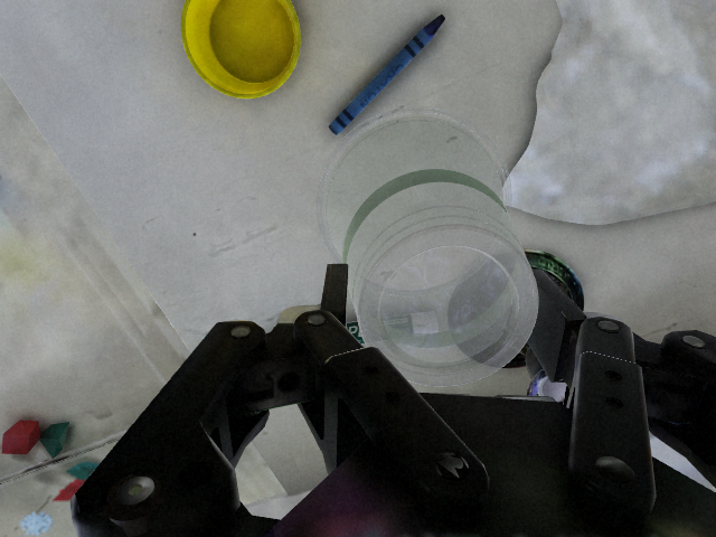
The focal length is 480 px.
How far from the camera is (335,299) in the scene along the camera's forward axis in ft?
0.451

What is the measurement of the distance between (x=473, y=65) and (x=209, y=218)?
18.5cm

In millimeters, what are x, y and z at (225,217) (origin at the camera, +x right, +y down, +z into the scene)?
(-85, -33, 306)

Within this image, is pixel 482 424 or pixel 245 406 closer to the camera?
pixel 482 424

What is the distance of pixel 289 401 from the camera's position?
122mm

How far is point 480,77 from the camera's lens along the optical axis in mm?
273

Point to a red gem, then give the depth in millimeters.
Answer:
(16, 441), 630 millimeters

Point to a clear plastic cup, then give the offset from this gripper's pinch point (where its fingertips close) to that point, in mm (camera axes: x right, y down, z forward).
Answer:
[411,200], offset (-10, -27, -28)

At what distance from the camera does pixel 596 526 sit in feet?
0.234

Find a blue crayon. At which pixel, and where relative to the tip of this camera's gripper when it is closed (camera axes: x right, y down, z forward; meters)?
(361, 97), offset (-0.024, -0.102, 0.096)

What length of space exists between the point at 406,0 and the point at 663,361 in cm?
22.3

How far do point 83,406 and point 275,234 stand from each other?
50.4 centimetres

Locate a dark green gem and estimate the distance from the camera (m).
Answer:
(55,439), 0.633 m

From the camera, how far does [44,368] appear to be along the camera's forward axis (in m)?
0.615

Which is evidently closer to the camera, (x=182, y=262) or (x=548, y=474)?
(x=548, y=474)

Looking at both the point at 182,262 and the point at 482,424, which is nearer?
the point at 482,424

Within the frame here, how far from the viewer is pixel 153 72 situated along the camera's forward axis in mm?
270

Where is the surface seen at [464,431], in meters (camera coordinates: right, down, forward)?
(0.020, 0.031, 0.090)

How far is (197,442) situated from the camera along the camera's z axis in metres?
0.082

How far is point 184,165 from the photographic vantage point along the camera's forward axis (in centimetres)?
29.2

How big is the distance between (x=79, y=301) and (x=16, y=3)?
398 mm
